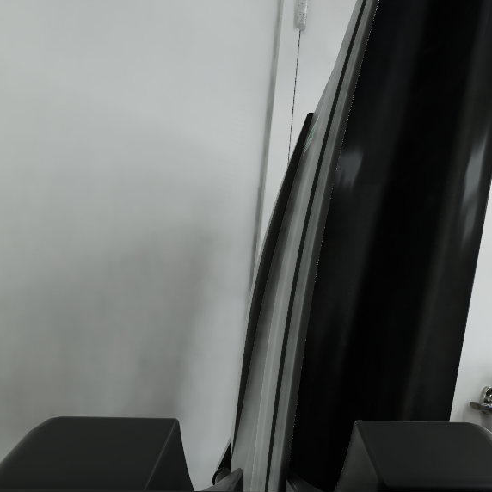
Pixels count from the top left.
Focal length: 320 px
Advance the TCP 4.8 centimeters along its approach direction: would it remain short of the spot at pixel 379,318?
no
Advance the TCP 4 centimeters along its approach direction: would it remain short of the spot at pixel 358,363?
no
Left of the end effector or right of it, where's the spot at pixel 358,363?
right
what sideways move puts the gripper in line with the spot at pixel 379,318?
50 millimeters to the right
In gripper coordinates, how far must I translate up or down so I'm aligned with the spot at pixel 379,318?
65 millimeters up
